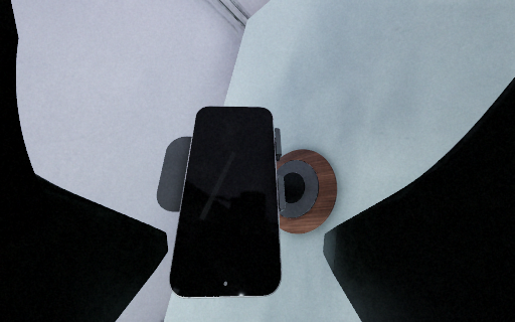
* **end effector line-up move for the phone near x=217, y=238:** Left by 2 cm, down by 2 cm
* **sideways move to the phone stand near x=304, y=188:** Right by 6 cm
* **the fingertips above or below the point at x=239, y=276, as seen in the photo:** Above
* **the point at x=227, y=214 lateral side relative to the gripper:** Left
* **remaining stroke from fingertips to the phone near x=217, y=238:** 2 cm
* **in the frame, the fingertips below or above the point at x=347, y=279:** Above
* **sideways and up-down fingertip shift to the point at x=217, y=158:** Left by 2 cm, up by 3 cm
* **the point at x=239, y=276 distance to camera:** 11 cm
